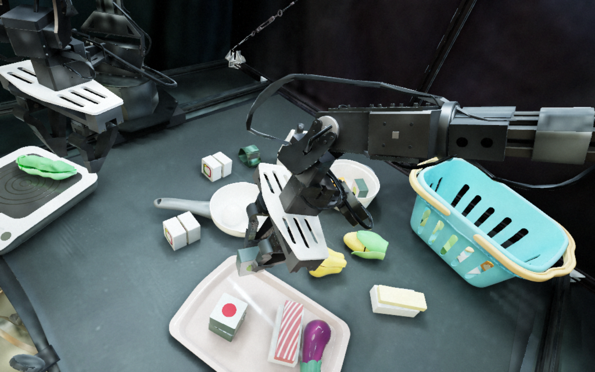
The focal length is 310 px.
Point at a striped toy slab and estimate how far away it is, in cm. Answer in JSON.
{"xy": [283, 349], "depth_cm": 38.8}
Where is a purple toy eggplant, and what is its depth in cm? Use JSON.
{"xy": [315, 341], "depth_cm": 40.5}
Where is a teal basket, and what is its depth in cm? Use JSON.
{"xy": [553, 245], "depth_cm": 53.3}
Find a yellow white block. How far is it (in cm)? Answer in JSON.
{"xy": [391, 293], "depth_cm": 48.4}
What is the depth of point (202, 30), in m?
0.876
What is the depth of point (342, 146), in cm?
28.3
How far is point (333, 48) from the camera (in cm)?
79.0
